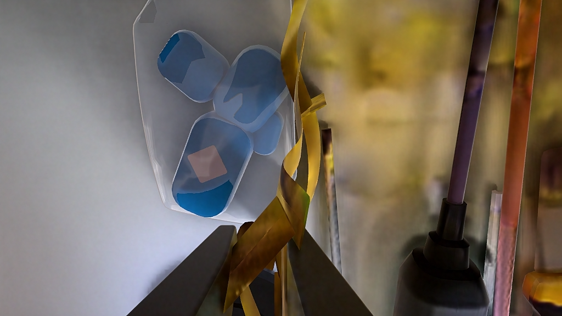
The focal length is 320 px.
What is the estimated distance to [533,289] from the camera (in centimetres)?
14.1

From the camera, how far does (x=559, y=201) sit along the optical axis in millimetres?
133

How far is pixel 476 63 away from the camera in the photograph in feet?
0.366

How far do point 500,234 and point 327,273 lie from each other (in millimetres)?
105

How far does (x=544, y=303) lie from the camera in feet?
0.456

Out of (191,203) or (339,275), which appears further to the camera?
(191,203)

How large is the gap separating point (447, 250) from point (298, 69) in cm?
8.9

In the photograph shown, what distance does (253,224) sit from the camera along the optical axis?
0.241 feet

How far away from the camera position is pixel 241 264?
0.070m

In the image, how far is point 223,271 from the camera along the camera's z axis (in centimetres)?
6.6

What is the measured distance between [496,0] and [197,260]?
12.1 centimetres

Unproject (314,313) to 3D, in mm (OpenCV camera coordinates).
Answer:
(5, 25, 51)

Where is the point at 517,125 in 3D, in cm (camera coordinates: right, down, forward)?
(8.5, -1.2, 11.7)

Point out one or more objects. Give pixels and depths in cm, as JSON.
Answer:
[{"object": "crumpled yellow strip", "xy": [268, 228], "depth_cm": 6.8}, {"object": "black screwdriver", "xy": [434, 281], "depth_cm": 12.4}]

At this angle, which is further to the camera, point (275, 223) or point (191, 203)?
point (191, 203)

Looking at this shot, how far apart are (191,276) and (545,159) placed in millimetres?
141

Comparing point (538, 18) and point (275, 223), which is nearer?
point (275, 223)

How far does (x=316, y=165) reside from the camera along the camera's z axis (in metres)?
0.135
